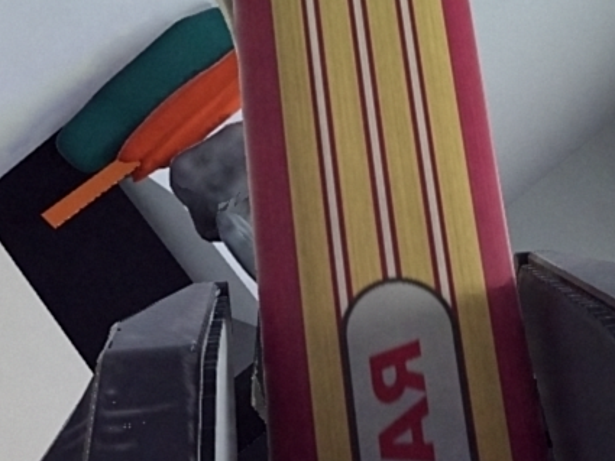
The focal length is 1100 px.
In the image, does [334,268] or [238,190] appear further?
[238,190]

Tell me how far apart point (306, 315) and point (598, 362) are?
0.024 meters

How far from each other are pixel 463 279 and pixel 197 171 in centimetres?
144.5

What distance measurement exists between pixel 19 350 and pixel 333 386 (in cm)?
70.5

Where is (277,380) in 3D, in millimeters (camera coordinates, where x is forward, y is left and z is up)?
(94, 3, -13)

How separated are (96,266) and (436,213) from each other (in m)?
1.529

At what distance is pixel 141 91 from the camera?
61.98 inches

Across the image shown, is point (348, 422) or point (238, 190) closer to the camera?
point (348, 422)

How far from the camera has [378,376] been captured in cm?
9.1

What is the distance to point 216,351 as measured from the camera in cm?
8.2

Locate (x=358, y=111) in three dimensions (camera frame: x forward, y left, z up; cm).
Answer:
(9.8, -0.5, 1.1)

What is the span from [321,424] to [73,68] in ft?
4.865

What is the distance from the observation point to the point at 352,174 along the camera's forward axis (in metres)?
0.096

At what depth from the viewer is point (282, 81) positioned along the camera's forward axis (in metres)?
0.099

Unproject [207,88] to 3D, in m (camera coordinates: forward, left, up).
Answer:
(1.534, 0.140, 0.199)

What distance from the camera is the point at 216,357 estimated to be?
0.081 metres

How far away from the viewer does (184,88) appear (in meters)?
1.547

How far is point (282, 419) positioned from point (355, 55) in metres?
0.033

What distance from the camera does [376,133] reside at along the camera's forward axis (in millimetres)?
97

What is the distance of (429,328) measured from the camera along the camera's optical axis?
0.092 meters
